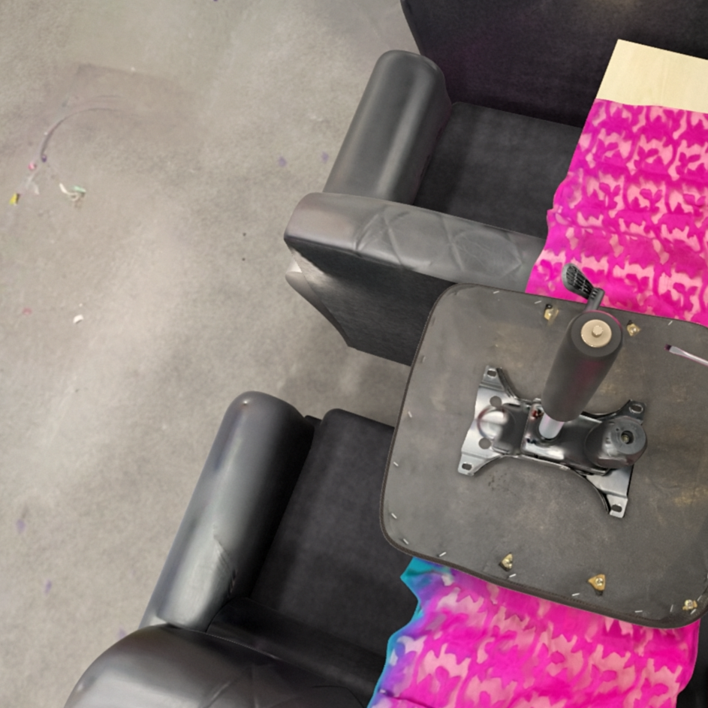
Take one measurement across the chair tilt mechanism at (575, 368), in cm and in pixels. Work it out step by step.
Actual size ≈ 27.1 cm
Edges: (548, 467), (598, 287)
Apparent size = √((598 − 548)² + (467 − 287)²) = 187 px
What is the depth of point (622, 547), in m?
0.805
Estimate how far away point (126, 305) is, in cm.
185.3
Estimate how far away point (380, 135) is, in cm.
133.8
